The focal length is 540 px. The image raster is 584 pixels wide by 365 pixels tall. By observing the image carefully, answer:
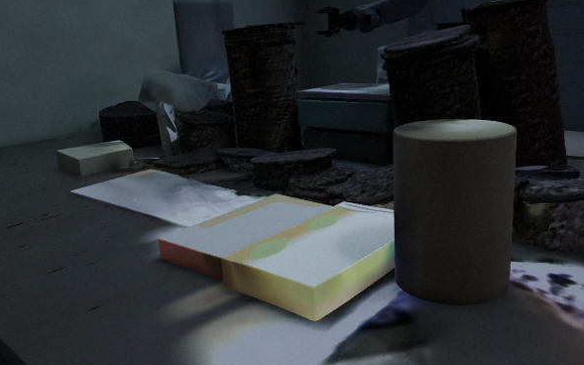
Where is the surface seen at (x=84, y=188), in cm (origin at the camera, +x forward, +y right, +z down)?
(136.0, -52.1, 1.6)

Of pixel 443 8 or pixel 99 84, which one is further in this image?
pixel 99 84

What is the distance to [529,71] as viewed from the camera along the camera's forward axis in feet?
4.103

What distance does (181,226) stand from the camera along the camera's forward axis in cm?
106.5

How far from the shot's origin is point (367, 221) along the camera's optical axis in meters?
0.903

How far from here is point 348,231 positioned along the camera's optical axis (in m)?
0.862

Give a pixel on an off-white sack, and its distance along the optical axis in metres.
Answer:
(187, 88), 1.873 metres

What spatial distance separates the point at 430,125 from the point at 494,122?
85 millimetres

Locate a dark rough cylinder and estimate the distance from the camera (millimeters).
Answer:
[281, 65], 1601 millimeters

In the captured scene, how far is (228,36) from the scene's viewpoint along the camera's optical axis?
1614 millimetres

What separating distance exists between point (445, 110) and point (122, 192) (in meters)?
0.780

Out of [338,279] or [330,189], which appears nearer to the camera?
[338,279]

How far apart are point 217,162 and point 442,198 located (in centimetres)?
92.6

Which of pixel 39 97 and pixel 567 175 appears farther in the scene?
pixel 39 97

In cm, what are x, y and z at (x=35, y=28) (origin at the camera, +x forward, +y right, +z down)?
(210.5, -100.2, -60.2)

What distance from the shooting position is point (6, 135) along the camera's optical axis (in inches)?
82.57

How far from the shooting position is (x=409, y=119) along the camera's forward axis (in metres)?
1.268

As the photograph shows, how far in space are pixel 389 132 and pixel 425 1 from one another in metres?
0.910

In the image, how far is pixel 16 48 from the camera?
6.797ft
